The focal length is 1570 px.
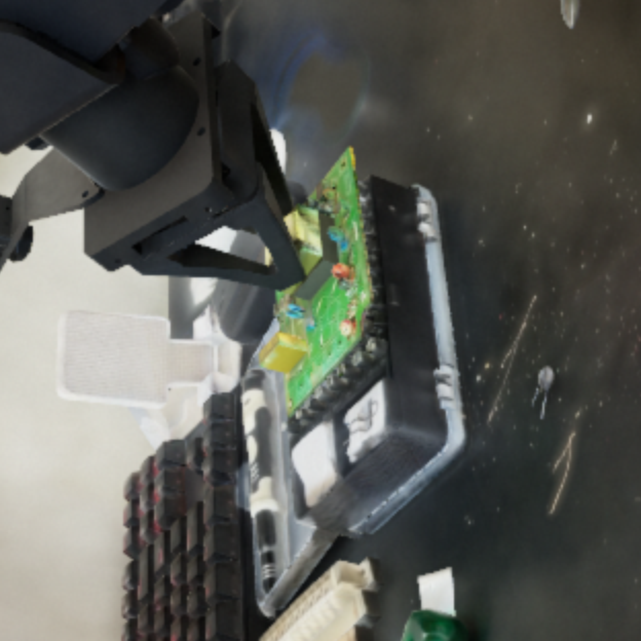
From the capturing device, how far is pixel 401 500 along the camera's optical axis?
2.376 ft

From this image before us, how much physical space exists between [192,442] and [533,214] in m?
0.280

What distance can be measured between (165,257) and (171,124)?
5.9cm

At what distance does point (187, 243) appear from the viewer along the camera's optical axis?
2.091 feet

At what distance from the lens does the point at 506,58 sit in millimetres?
763

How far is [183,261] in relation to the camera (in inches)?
25.88

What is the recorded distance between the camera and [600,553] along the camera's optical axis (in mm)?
597

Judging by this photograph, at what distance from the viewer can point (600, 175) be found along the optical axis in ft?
2.185

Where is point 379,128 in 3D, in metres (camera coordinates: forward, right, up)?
(0.866, 0.032, 0.104)

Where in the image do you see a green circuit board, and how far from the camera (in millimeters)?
[337,257], 693 millimeters

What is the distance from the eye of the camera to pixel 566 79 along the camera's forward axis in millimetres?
711

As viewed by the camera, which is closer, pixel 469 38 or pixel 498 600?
pixel 498 600

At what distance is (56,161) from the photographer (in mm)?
659

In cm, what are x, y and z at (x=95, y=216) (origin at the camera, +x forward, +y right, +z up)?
(62.8, -9.0, 4.1)

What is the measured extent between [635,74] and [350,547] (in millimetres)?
266

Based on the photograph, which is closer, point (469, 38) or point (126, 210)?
point (126, 210)

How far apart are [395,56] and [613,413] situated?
0.323m

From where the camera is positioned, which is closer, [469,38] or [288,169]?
[469,38]
